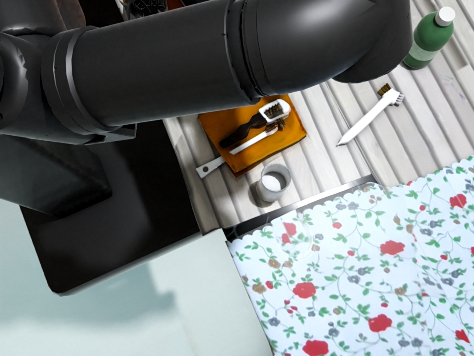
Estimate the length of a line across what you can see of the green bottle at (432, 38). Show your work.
Physical size ≈ 6.4 cm
Opposite edges: (417, 25), (442, 47)
Apparent size = sqrt((442 - 417)^2 + (47 - 25)^2) = 33 px
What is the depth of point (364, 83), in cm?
101.2
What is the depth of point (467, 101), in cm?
100.1
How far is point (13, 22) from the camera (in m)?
0.435
